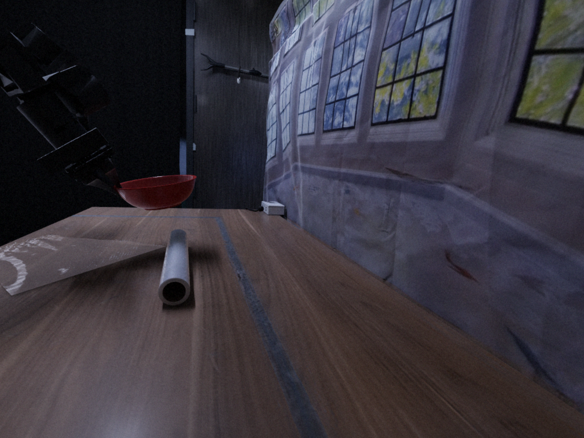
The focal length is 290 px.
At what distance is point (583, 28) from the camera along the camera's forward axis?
0.937 ft

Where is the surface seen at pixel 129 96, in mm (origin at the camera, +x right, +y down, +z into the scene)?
(-1145, -861, 2131)

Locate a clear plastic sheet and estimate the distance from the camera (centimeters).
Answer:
(46,252), 59.4 centimeters

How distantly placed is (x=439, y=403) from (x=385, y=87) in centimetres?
50.8

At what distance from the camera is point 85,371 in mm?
277

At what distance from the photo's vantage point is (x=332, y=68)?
2.558 feet

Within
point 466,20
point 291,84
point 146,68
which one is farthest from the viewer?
point 146,68

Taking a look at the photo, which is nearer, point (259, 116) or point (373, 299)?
point (373, 299)

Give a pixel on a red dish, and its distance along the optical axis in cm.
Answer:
(142, 191), 56.4 cm

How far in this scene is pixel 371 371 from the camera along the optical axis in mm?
298

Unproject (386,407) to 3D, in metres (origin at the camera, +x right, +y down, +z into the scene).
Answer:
(0.084, 0.167, 0.253)

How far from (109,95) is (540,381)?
100.14 inches

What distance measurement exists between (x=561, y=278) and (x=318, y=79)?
75.1 centimetres

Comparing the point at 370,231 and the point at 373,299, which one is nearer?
the point at 373,299

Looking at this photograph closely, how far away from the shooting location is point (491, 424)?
9.47 inches

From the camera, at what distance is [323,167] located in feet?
2.680

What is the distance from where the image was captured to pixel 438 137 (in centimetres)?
44.0

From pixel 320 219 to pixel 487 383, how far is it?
0.610m

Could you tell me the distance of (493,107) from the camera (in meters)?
0.363
